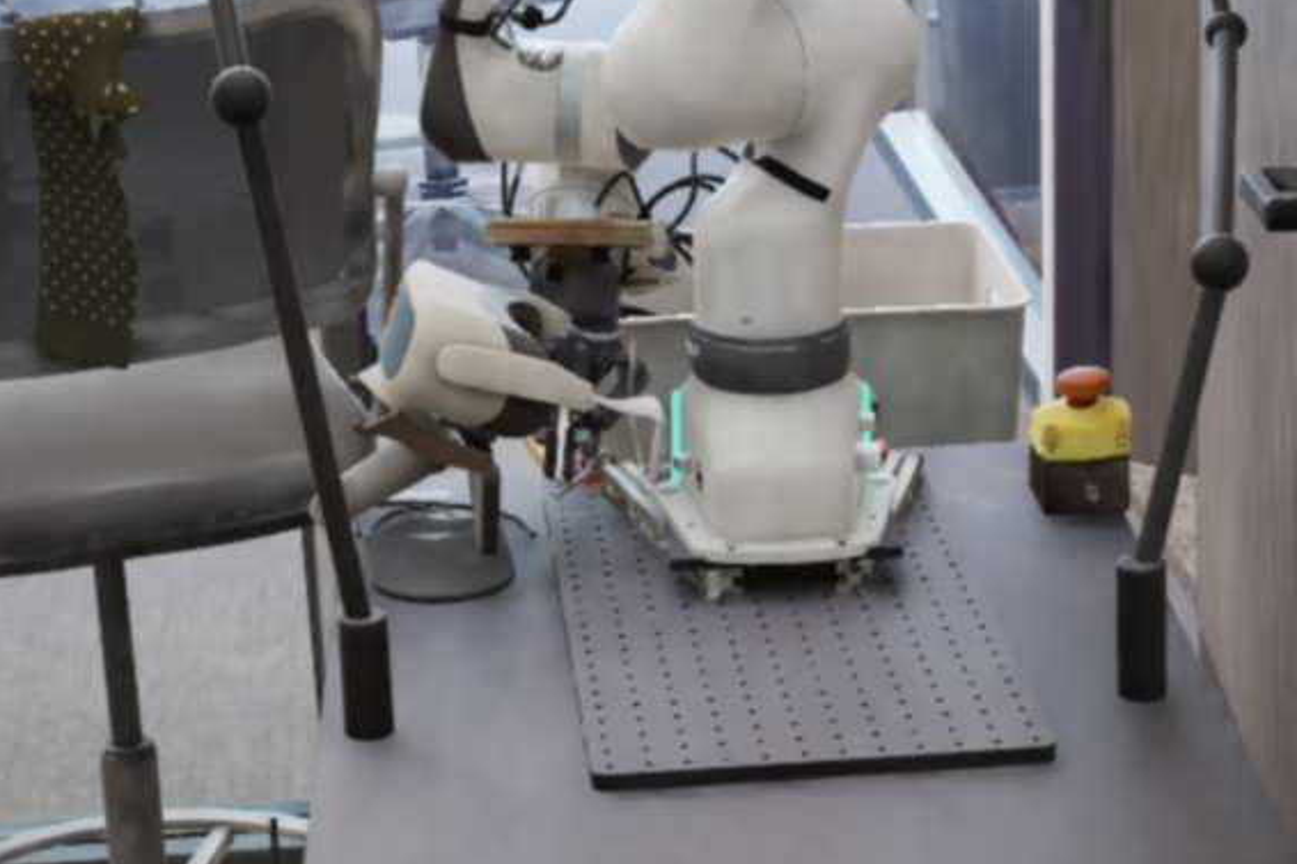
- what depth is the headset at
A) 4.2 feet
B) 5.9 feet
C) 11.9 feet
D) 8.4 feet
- D
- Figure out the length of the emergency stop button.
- 0.4 feet.
